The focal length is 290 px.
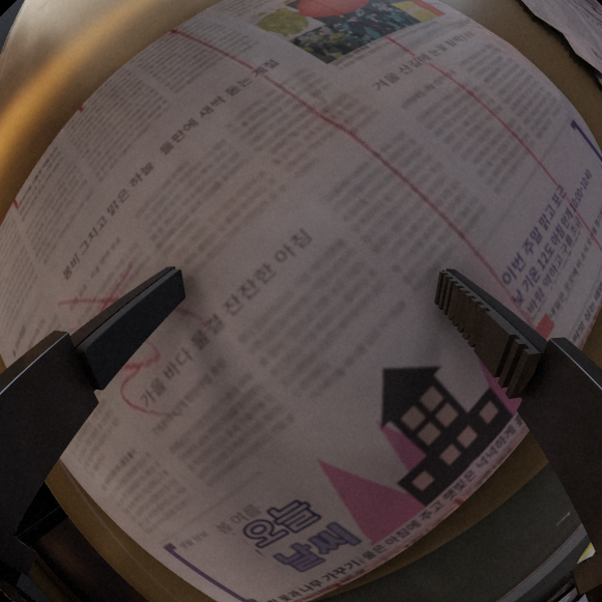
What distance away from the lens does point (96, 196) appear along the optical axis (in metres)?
0.115

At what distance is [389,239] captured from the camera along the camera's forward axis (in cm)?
10.4

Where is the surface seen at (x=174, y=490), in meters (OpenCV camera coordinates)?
(-0.058, 0.086, 0.103)

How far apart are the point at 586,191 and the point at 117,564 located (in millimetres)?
382

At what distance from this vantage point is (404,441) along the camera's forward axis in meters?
0.098

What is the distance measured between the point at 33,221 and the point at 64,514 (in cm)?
44.6

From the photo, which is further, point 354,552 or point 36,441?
point 354,552

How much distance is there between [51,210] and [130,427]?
0.420 feet

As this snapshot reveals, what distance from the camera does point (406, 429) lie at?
0.324 ft

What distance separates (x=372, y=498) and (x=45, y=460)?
0.114 m

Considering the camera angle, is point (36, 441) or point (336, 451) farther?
point (336, 451)

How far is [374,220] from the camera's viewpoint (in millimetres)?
105

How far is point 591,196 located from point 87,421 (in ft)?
0.986

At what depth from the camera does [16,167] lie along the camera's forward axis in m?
0.128

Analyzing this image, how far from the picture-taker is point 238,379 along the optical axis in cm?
10.2

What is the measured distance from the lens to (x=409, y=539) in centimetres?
9.5

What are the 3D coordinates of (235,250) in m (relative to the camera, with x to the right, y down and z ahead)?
(-0.025, -0.019, 0.106)

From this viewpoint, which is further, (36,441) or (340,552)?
(340,552)

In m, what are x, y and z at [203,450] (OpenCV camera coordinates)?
(-0.040, 0.060, 0.102)

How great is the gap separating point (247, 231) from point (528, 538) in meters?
0.248

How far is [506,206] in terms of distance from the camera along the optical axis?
0.336 feet
